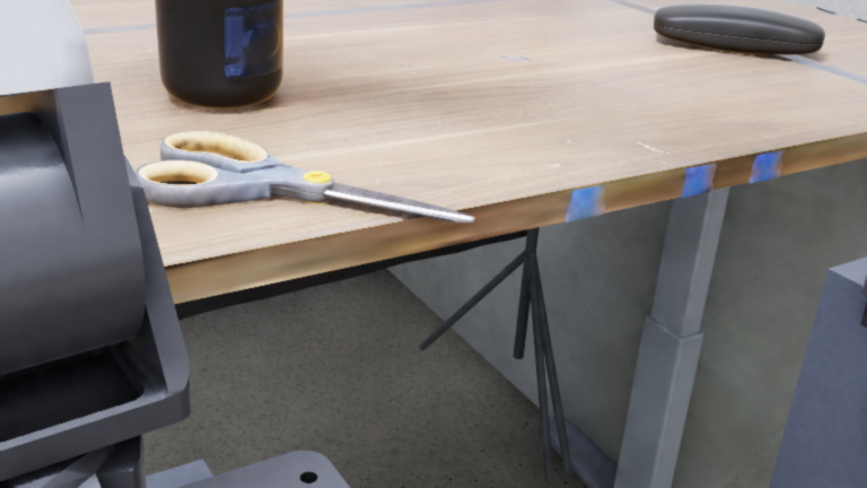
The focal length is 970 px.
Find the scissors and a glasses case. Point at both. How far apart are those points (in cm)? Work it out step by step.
Scissors: pixel (313, 186), depth ≈ 56.4 cm
Glasses case: pixel (768, 28), depth ≈ 92.9 cm
Difference across the image ≈ 42.8 cm
Depth difference = 92.9 − 56.4 = 36.5 cm
Total distance = √(difference across the image² + depth difference²) = √(42.8² + 36.5²) = 56.3 cm
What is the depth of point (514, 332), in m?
1.915
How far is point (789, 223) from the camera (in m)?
1.279
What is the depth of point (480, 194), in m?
0.597
